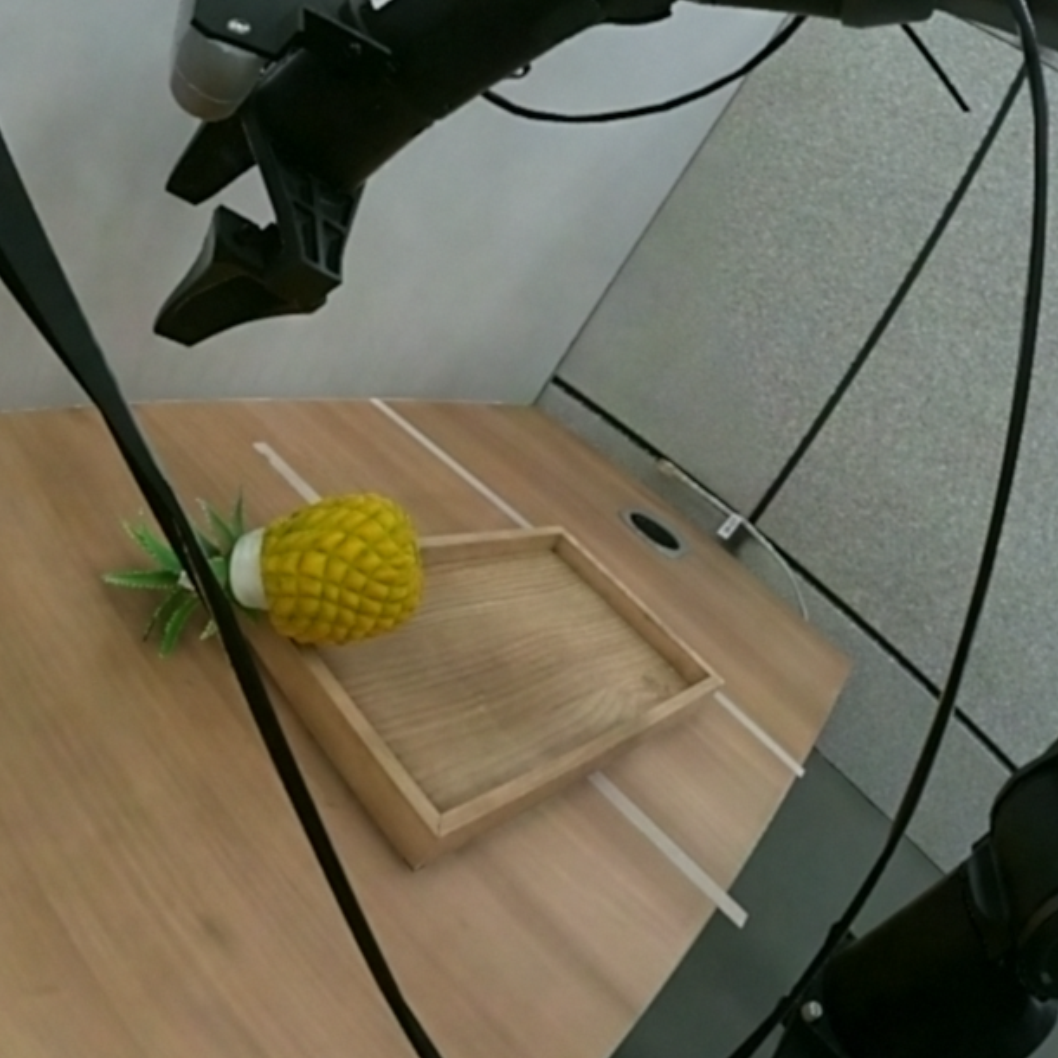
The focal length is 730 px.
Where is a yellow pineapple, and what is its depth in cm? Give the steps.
Position in the image: (316, 577)
Edge pixels: (299, 642), (309, 504)
Size in the image = √((309 − 299)² + (642 − 504)²) = 138 px
Physical size ≈ 5.5 cm
Depth = focal length × physical size ÷ size in the image = 730 × 5.5 ÷ 138 = 29.1 cm
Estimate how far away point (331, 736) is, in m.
0.284
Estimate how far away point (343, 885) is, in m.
0.125
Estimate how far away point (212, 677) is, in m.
0.295
